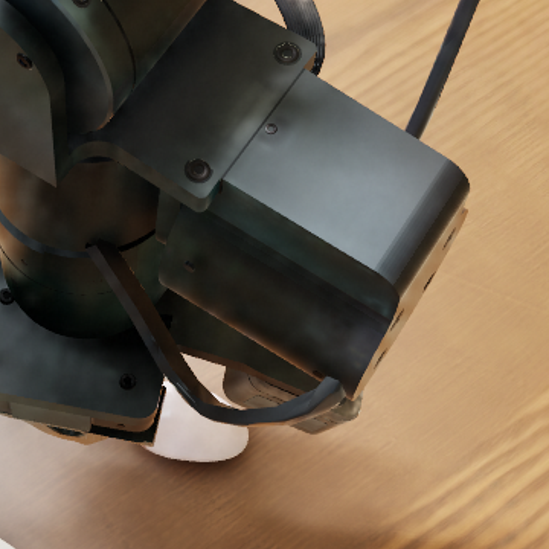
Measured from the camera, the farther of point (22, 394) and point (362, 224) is point (22, 394).
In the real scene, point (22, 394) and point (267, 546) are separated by 18.0 cm, point to point.
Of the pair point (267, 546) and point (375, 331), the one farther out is point (267, 546).
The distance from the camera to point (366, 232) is 30.9 cm.
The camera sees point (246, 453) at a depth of 57.1 cm.
